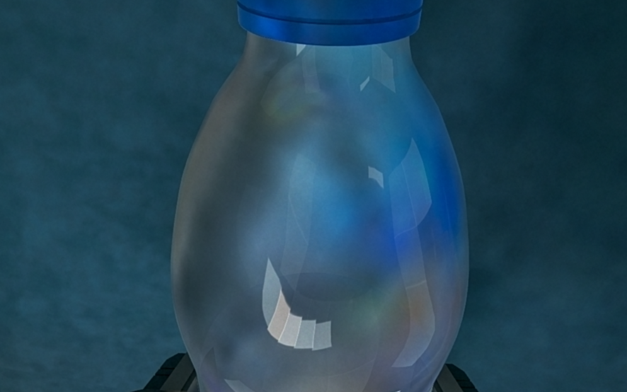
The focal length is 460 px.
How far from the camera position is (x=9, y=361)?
0.624 feet

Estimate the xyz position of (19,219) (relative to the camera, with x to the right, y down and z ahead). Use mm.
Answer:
(-95, 7, 149)

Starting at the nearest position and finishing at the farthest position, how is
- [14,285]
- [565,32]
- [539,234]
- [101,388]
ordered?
[565,32] → [539,234] → [14,285] → [101,388]

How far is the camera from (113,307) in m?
0.17

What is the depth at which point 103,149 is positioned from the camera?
0.439 feet

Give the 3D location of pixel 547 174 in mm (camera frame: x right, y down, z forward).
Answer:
(67, -6, 133)

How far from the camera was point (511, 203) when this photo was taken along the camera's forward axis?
13.9 centimetres

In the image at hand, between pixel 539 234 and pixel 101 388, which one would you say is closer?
pixel 539 234

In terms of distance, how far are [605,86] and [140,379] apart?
0.20 metres

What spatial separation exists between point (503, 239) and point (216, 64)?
10.1 cm

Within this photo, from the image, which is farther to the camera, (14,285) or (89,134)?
(14,285)

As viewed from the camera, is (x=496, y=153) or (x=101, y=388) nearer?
(x=496, y=153)

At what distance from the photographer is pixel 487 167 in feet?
0.43

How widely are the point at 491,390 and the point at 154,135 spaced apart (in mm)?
163

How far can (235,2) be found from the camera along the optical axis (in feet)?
0.36

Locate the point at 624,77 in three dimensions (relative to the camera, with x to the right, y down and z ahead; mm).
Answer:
(78, -30, 117)

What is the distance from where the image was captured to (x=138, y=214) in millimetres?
146

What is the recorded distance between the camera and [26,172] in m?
0.14

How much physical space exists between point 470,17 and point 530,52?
0.059ft

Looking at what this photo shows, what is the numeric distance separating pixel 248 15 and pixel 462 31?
64mm

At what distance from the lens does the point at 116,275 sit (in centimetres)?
16.1

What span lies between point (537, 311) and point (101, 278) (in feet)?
0.50

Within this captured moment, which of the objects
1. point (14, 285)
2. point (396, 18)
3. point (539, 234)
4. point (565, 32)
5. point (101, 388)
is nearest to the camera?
point (396, 18)
